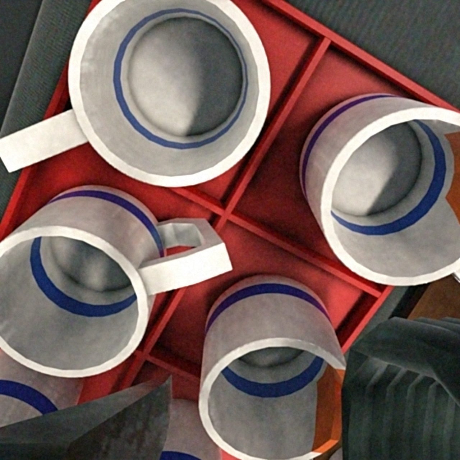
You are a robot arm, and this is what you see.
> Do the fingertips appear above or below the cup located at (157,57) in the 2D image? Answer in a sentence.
In the 2D image, the fingertips are below the cup located at (157,57).
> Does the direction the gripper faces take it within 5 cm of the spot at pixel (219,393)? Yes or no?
yes
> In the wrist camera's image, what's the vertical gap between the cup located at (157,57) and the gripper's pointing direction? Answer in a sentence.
For the arm to point straight at the cup located at (157,57), its up/down shift in the gripper's own frame is 10.7 cm up.
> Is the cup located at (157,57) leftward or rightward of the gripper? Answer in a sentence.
Aligning the TCP with the cup located at (157,57) requires a shift to the left.
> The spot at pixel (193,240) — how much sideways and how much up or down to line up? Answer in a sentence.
The lateral and vertical move bringing the gripper in line with the spot at pixel (193,240) is 2.9 cm to the left and 3.9 cm up.
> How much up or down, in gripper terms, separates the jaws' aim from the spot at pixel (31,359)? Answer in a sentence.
Viewed through the wrist-mounted camera, the spot at pixel (31,359) is displaced vertically from the gripper's boresight by 0.4 cm up.
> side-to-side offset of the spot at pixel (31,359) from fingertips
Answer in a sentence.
Laterally, the spot at pixel (31,359) lies away from the gripper tips by 8.3 cm to the left.
